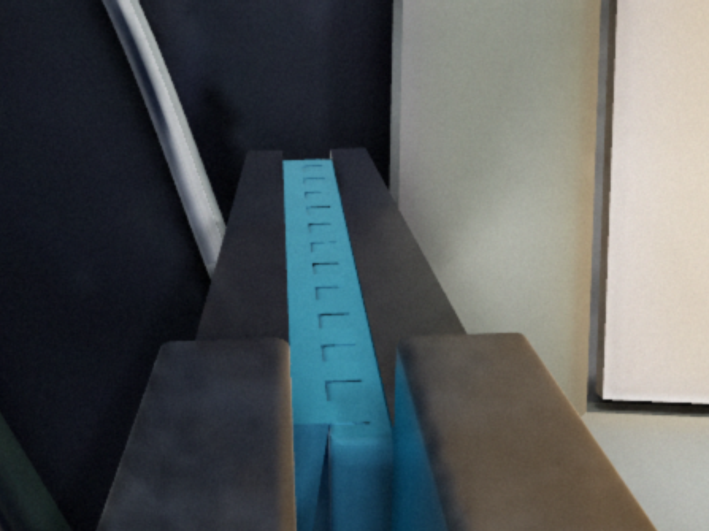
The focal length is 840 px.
Determine whether the gripper is lined up with point x=601, y=8 to a tolerance of 1 inch.
(A) No
(B) Yes
(A) No
What move in the plane perpendicular to the gripper's axis makes the tool tip face the white charger cable head-on?
left by 0.5 inches, up by 0.1 inches
Alignment to point x=202, y=159, two components please: lateral and vertical.
left by 0.5 inches, up by 0.1 inches
the move, not forward, that aims the claw at point x=254, y=18?
left by 0.2 inches, up by 0.7 inches
